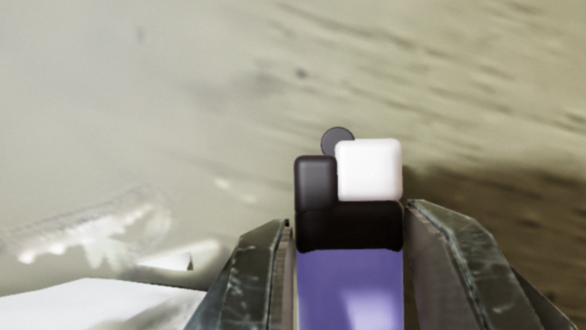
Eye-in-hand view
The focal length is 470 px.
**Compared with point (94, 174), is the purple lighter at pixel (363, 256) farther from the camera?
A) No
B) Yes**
A

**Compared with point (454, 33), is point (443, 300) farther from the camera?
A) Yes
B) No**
B

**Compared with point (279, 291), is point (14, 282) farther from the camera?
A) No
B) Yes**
B

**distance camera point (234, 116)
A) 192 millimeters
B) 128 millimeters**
B

